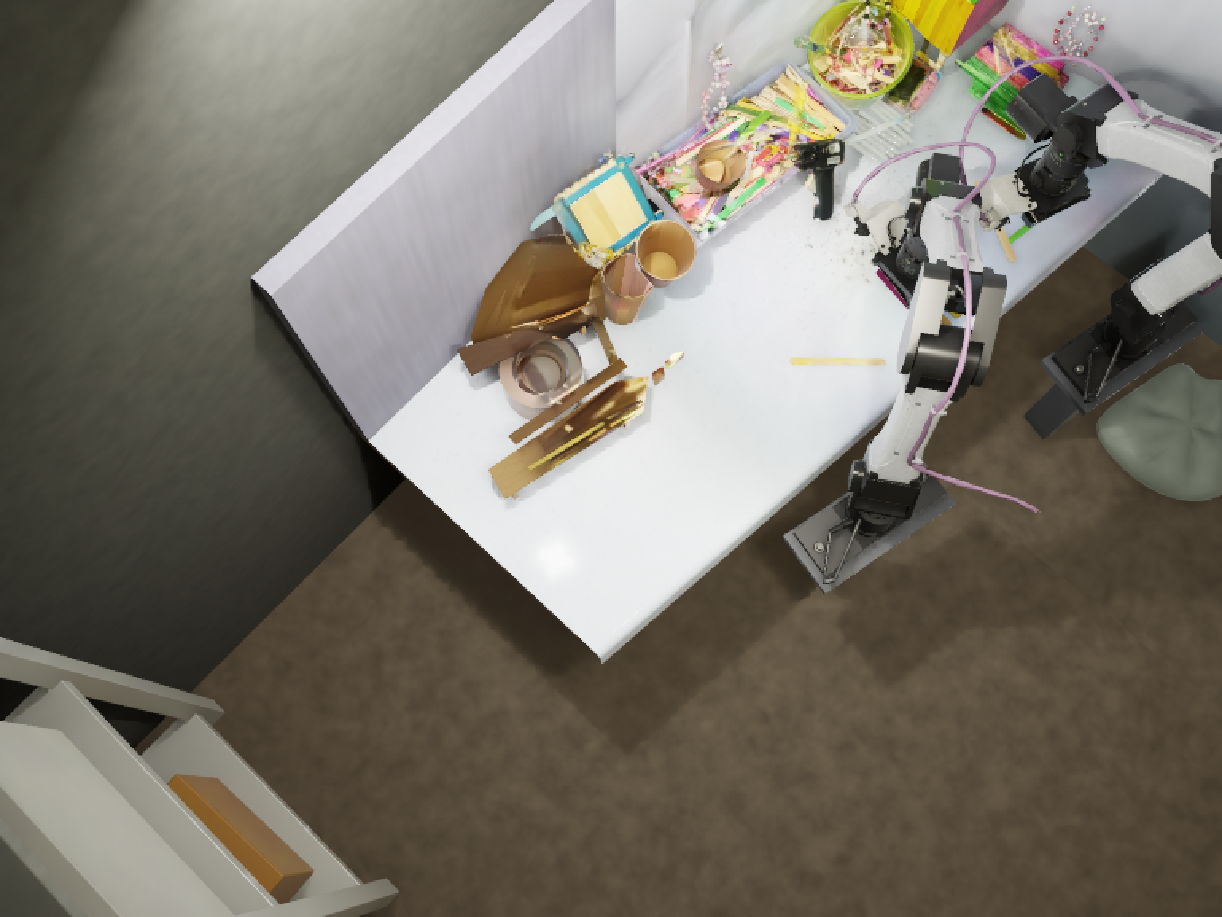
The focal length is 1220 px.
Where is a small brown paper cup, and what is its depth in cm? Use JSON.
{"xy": [731, 159], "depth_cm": 175.6}
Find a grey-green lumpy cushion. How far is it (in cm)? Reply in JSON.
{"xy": [1163, 441], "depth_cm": 199.2}
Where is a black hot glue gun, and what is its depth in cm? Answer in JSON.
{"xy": [818, 183], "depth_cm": 176.4}
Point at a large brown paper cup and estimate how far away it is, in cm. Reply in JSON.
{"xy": [669, 244], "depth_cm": 175.5}
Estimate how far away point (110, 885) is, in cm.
111.5
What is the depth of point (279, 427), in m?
1.549
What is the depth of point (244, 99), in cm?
105.3
